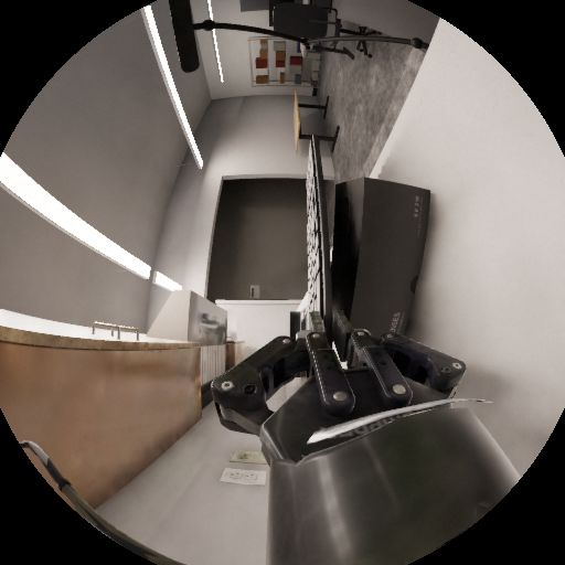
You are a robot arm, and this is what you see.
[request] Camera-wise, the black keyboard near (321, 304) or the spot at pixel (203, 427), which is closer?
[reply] Comparing how far the black keyboard near (321, 304) and the spot at pixel (203, 427) are from the camera, the nearer is the black keyboard near (321, 304).
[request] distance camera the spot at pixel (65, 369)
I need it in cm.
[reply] The range from the camera to the spot at pixel (65, 369) is 19.2 centimetres.
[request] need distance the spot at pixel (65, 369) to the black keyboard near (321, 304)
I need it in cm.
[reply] The vector from the spot at pixel (65, 369) to the black keyboard near (321, 304) has a length of 40.1 centimetres.
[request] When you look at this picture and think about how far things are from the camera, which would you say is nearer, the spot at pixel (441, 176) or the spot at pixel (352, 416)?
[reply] Of the spot at pixel (441, 176) and the spot at pixel (352, 416), nearest the camera position is the spot at pixel (352, 416).
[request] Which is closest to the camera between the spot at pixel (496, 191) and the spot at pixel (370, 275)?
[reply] Depth-wise, of the spot at pixel (496, 191) and the spot at pixel (370, 275), the nearer is the spot at pixel (496, 191).
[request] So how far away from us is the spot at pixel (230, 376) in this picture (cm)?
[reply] Seen from the camera, the spot at pixel (230, 376) lies at a depth of 8.6 centimetres.
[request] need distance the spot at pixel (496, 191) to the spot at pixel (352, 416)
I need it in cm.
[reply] As the crow flies, the spot at pixel (496, 191) to the spot at pixel (352, 416) is 16.6 centimetres.
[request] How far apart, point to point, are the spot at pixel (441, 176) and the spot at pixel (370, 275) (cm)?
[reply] Straight-line distance, the spot at pixel (441, 176) to the spot at pixel (370, 275): 12.2 centimetres.
